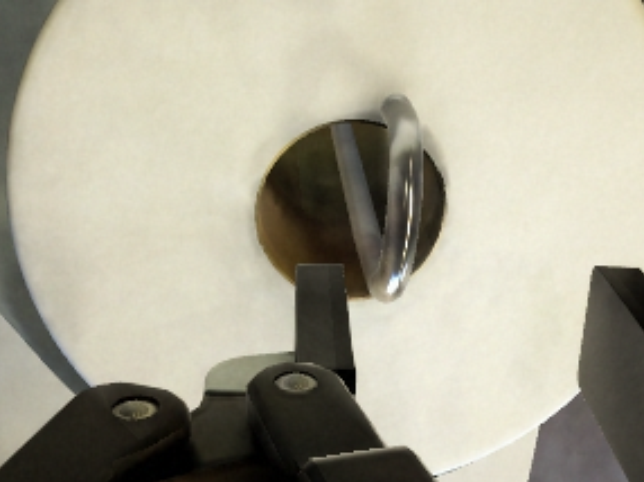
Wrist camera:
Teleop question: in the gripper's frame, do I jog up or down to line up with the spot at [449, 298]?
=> down
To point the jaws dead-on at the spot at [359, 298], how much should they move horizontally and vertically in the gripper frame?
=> 1.2 cm to the left and 2.3 cm down
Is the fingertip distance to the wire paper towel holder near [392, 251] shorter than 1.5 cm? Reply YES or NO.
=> NO
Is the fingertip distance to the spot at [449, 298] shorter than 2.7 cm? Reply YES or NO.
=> NO
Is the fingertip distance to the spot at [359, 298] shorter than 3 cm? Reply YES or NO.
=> NO
